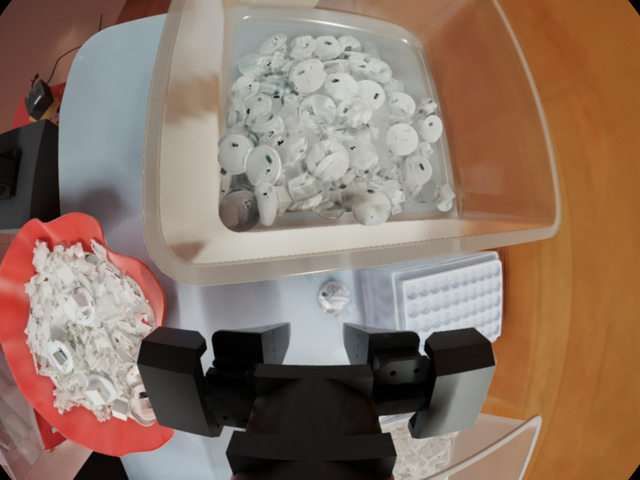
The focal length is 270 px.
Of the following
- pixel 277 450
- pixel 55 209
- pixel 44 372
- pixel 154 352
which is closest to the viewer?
pixel 277 450

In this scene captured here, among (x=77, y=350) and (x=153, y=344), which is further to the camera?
(x=77, y=350)

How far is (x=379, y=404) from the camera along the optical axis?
110mm

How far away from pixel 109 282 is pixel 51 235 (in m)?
0.078

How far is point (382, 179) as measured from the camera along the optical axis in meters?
0.261

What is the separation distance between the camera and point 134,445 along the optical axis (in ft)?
0.497

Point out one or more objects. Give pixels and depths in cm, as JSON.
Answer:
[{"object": "loose white housing", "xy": [337, 290], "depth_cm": 24.8}, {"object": "whitish round disc", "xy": [317, 108], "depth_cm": 21.6}, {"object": "round housing", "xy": [100, 387], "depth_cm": 15.3}, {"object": "thin white square", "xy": [111, 307], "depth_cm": 17.3}]

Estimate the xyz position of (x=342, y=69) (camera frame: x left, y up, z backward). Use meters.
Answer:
(-0.025, 0.184, -0.249)

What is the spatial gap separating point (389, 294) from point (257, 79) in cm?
23.0

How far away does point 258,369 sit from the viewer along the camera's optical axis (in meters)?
0.101

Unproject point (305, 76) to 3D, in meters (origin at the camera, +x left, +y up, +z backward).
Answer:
(0.013, 0.148, -0.213)

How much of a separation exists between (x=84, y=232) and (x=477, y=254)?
0.365 metres

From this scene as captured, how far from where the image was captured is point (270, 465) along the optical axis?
55 millimetres

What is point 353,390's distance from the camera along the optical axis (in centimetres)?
9.5

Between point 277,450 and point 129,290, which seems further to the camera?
point 129,290

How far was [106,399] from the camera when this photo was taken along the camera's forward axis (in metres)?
0.154

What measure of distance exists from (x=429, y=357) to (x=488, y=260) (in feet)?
0.550

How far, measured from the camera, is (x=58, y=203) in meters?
0.242
